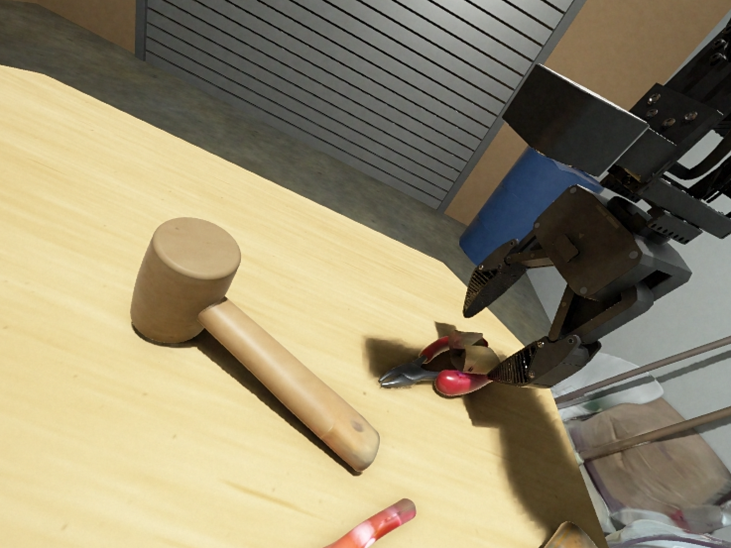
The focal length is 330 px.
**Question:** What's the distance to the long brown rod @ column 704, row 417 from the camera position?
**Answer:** 113.5 cm

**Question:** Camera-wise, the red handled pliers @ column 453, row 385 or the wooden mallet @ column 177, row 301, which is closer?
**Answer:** The wooden mallet

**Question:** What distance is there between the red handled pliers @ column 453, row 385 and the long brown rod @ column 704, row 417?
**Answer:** 141.5 cm

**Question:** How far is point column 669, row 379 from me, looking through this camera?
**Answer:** 152.5 cm

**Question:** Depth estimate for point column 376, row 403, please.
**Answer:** 28.6 cm

